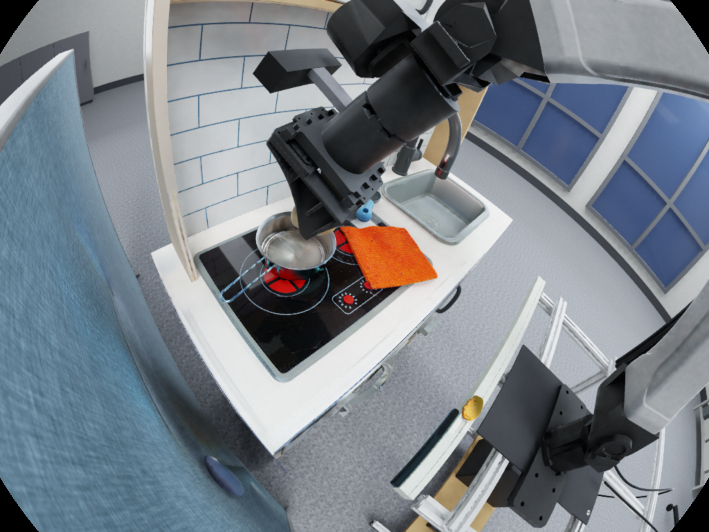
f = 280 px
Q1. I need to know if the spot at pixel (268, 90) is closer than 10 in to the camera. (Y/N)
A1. Y

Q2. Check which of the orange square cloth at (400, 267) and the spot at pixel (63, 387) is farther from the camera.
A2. the orange square cloth at (400, 267)

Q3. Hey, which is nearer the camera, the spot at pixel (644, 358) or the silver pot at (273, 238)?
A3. the spot at pixel (644, 358)

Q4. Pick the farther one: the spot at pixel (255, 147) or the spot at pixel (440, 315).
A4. the spot at pixel (440, 315)

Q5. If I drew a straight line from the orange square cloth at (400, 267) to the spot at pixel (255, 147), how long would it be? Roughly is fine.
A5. 10 in

